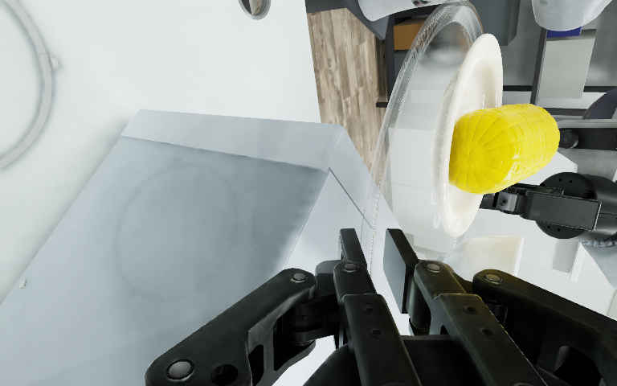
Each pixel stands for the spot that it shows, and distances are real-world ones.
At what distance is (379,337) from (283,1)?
21.41 inches

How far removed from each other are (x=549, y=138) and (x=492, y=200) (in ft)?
0.386

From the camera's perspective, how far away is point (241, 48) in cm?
47.5

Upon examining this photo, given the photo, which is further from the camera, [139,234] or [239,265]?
[139,234]

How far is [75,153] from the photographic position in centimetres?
33.6

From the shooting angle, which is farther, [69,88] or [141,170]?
[69,88]

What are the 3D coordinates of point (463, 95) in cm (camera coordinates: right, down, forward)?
(10.3, -6.5, 23.6)

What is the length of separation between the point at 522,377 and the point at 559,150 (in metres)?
0.468

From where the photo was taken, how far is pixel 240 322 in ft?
0.307

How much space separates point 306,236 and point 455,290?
0.111 meters

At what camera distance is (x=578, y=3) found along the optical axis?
1.767ft

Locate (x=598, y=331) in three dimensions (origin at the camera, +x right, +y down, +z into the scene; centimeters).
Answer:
(7.5, 3.6, 9.1)

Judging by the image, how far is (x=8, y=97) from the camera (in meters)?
0.289

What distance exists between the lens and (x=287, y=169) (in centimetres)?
22.6

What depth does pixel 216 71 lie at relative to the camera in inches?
17.68

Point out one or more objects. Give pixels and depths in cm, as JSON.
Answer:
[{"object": "thin grey ring", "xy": [43, 59], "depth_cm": 29.6}, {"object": "cream plate", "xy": [481, 86], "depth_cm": 27.2}, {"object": "yellow corn cob", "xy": [496, 152], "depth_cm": 17.7}]

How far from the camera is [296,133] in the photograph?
0.777 ft

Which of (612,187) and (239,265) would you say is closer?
(239,265)
